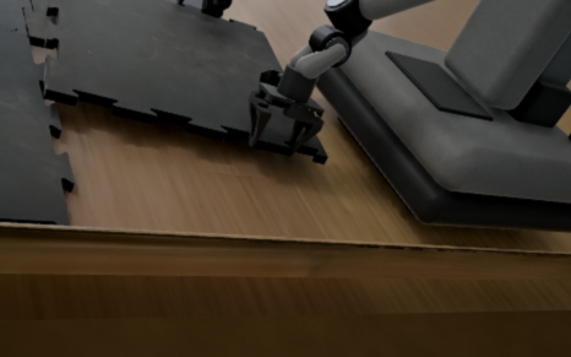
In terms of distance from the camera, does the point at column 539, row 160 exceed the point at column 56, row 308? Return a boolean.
true
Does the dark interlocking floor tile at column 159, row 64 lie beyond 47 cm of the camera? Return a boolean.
true
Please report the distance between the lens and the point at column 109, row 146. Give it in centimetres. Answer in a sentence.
The estimated depth of the point at column 109, row 146 from the camera is 100.5 cm.
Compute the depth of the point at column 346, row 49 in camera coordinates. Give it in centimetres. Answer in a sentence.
The range from the camera to the point at column 346, row 49 is 105.6 cm.
